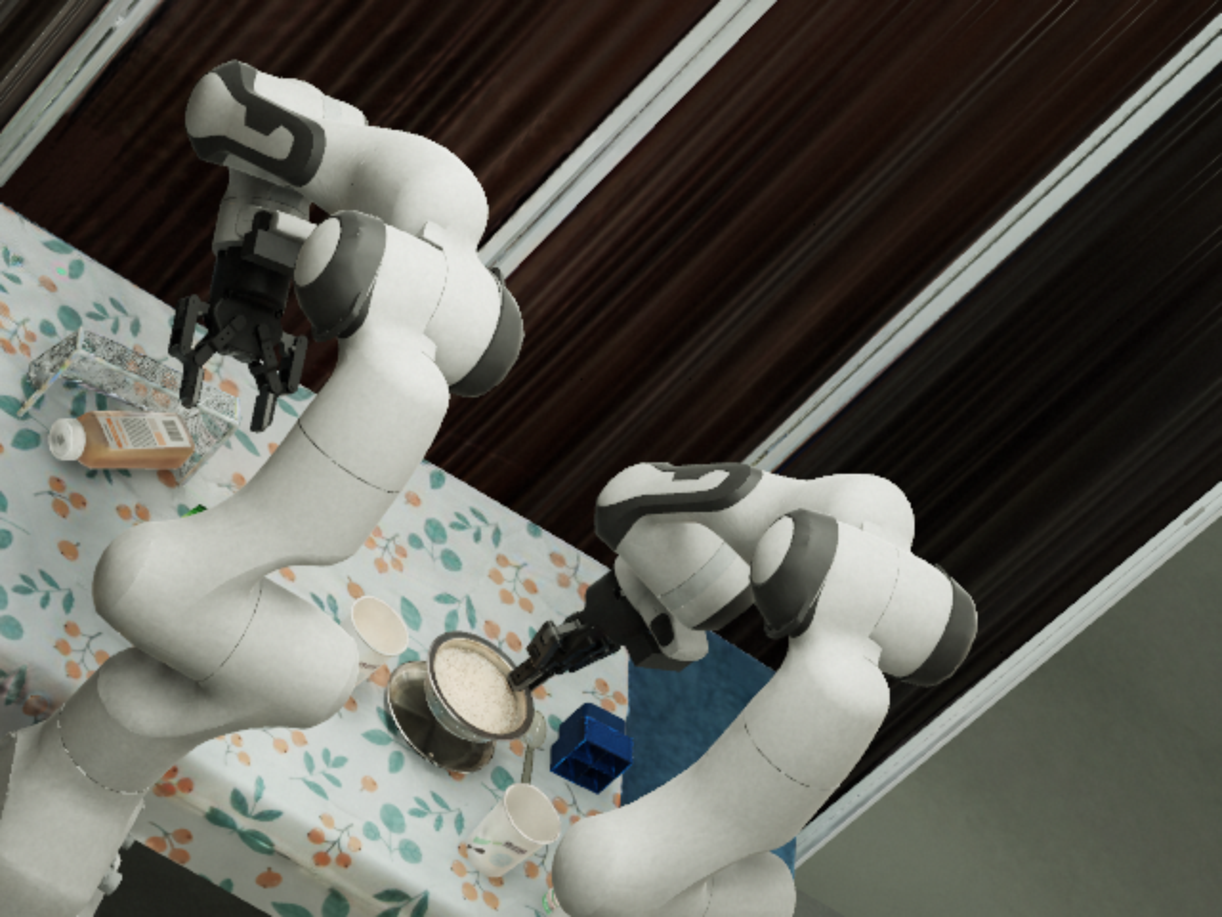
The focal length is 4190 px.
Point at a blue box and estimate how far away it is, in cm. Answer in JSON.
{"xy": [602, 738], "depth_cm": 441.4}
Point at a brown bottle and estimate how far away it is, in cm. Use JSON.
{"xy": [161, 430], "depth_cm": 429.6}
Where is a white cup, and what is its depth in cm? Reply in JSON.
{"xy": [526, 814], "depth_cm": 428.5}
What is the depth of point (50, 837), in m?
3.770
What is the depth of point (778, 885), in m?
3.889
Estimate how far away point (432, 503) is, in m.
4.575
